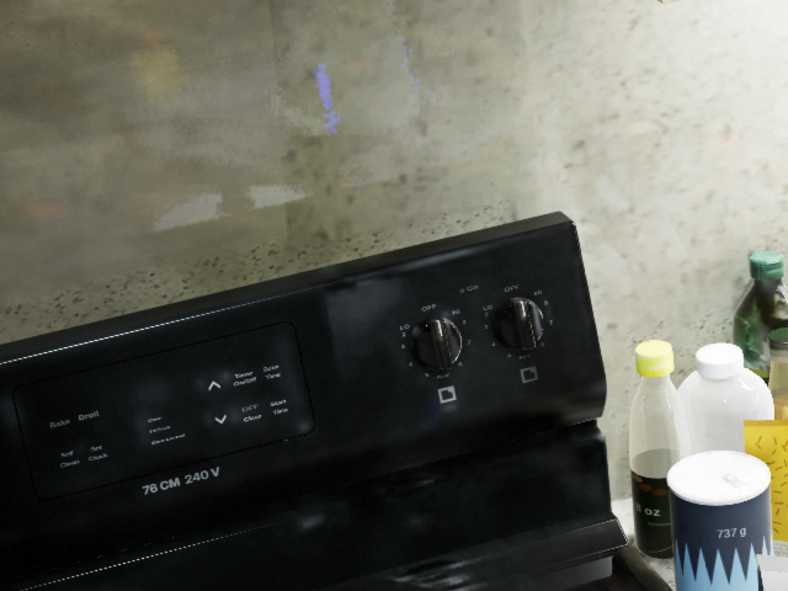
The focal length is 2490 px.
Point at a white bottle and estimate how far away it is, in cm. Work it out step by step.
Position in the image: (697, 427)
Endpoints: (673, 417), (773, 405)
Size in pixels = √((773 - 673)² + (417 - 405)²) = 101 px
Physical size ≈ 8.6 cm
Depth = focal length · physical size / size in pixels = 2490 · 8.6 / 101 = 212.0 cm
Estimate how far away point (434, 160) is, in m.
2.153
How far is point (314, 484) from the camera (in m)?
2.082
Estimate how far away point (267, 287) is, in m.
2.057
